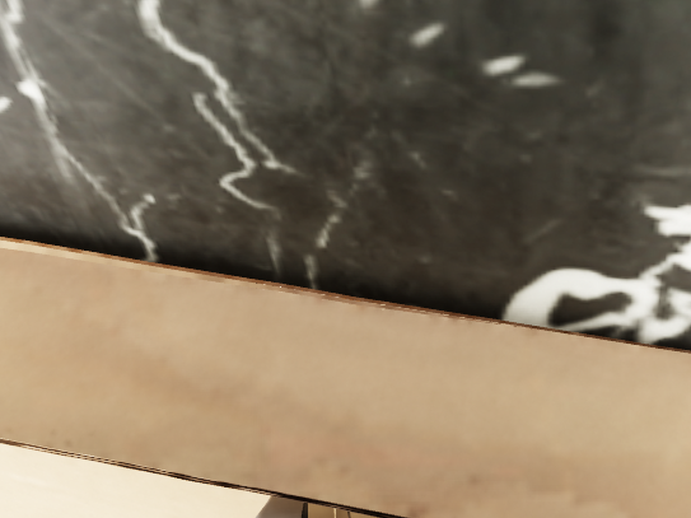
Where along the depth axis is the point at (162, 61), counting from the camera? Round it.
It's 0.11 m away.
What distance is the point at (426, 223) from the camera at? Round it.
That's 0.12 m.
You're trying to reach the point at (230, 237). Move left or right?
Left!
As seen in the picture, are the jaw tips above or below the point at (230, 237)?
In the picture, the jaw tips are below the point at (230, 237).
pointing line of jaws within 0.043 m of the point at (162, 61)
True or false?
False
